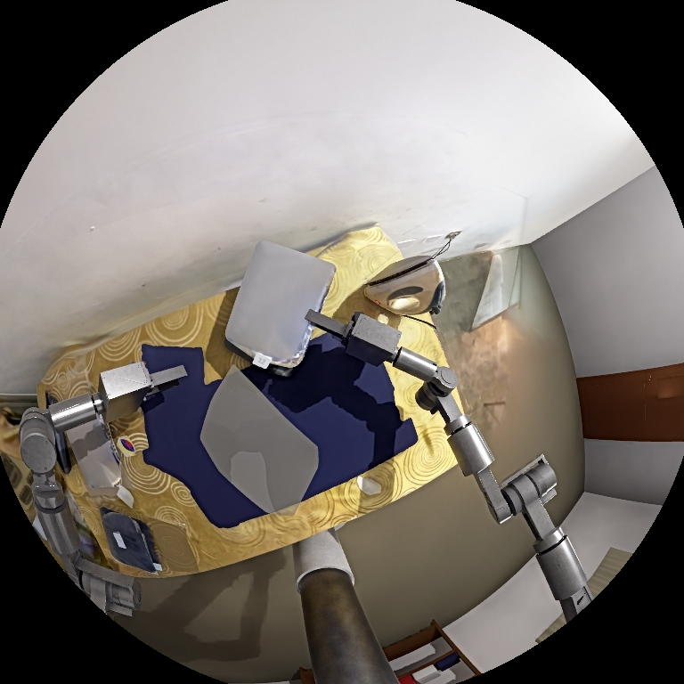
Q: From where this photo was taken, how far away is the point at (x=293, y=388) (centimetres)?
A: About 58.0 centimetres
Q: Find the distance between the cream steam iron at (x=393, y=279) and the camera. Report lengths in centimetres.
A: About 52.8 centimetres
Q: Compute the depth of the flat grey sheet at (x=276, y=465) in camera coordinates. Report lengths in centimetres.
A: About 51.1 centimetres
Q: Calculate the distance from the cream steam iron at (x=393, y=279) to the translucent plastic film at (x=174, y=543). Report lengths in centimetres.
A: About 92.9 centimetres
